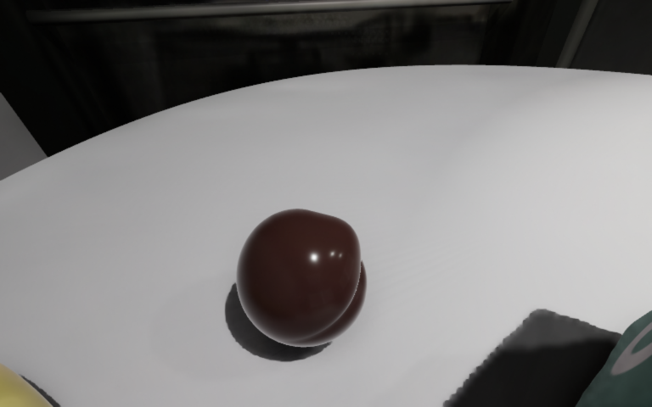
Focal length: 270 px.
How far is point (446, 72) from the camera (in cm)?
53.8
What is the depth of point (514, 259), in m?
0.147
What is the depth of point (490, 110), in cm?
34.6
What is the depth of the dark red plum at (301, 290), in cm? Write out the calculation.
Real size ~ 4.7 cm
Edges: (301, 208), (301, 346)
Apparent size = 346 - 208 = 138 px
Distance from the camera = focal length * real size / apparent size = 270 * 4.7 / 138 = 9.2 cm
